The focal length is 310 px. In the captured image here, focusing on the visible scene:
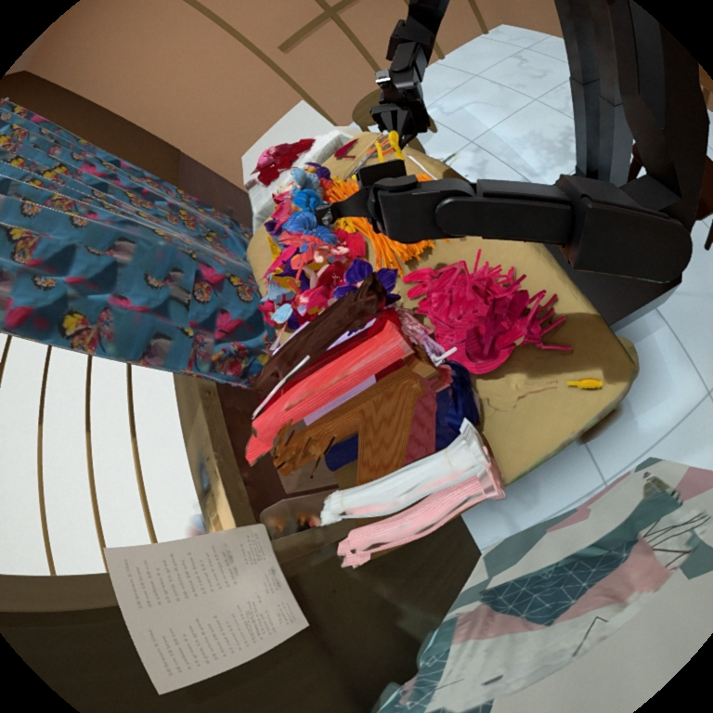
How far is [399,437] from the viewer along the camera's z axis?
1.629ft

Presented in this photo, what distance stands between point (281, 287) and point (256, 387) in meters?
0.331

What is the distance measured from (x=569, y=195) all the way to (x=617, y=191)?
2.62 inches

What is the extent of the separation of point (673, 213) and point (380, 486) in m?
0.579

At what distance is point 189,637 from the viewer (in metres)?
0.237

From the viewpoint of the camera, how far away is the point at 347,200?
386mm

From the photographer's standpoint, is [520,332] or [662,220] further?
[520,332]

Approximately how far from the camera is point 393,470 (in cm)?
52.8

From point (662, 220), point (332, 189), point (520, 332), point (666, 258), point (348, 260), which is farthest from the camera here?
point (332, 189)

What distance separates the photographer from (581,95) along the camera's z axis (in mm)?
366

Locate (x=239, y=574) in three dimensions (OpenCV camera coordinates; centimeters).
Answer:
(-17.6, 32.9, 36.7)

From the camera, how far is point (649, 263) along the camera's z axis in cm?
22.3

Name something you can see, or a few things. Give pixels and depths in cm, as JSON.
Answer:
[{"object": "paper sheet", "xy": [239, 615], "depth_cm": 31.2}, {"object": "pink artificial flower", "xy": [519, 332], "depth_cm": 46.0}]

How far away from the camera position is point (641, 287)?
0.727m

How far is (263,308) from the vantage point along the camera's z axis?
804 mm

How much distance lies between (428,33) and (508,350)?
77.9 centimetres

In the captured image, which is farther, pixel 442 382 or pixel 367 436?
pixel 367 436

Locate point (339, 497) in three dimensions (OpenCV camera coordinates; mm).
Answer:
(-31, 257, 529)
